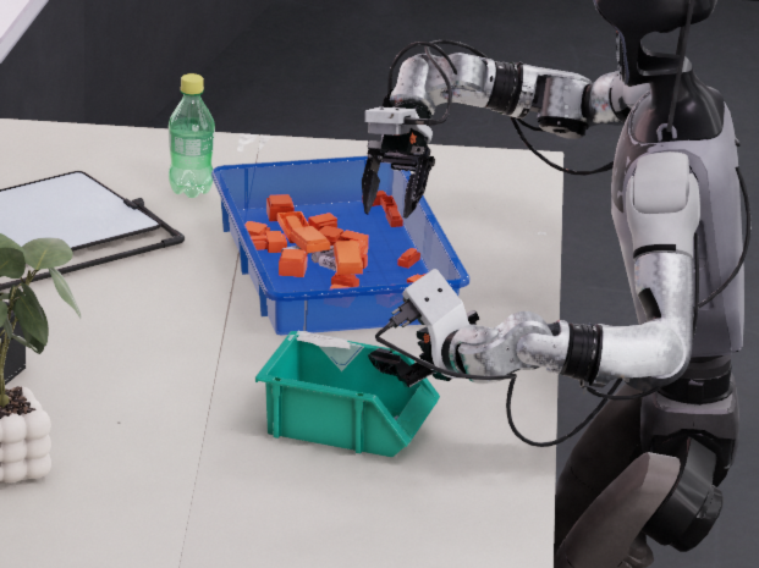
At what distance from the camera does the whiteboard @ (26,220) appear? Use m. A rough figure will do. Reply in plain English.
The z-distance from the camera to the whiteboard @ (26,220) is 4.6 m.
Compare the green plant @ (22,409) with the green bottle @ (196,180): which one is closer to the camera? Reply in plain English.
Between the green plant @ (22,409) and the green bottle @ (196,180), the one closer to the camera is the green plant.
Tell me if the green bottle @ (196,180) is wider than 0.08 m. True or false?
false
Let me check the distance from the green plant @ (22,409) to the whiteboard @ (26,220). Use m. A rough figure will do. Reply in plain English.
A string stretched from the green plant @ (22,409) to the whiteboard @ (26,220) would measure 0.6 m.
